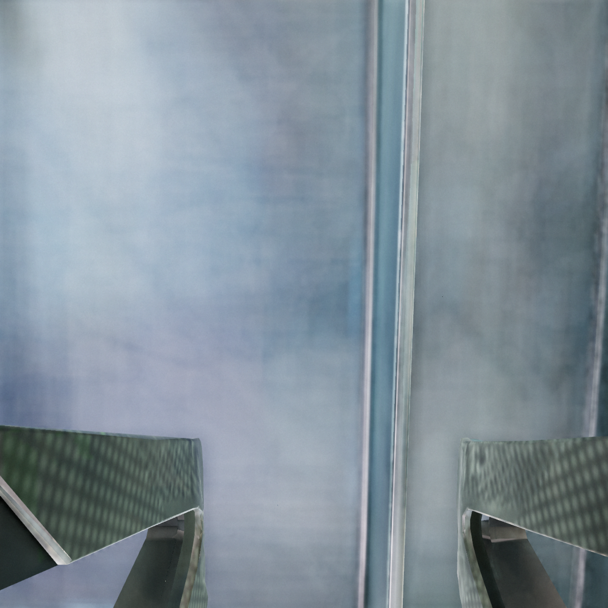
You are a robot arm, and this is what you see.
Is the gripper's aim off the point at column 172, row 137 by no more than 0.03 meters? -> No
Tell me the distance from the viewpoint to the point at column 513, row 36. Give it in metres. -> ~0.110 meters
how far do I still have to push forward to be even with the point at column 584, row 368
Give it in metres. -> ~0.033 meters
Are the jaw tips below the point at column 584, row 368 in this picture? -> Yes
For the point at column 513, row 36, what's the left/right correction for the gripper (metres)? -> 0.037 meters to the right
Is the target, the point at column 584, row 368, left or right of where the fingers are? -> Right
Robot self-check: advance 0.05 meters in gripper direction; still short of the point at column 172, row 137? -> No
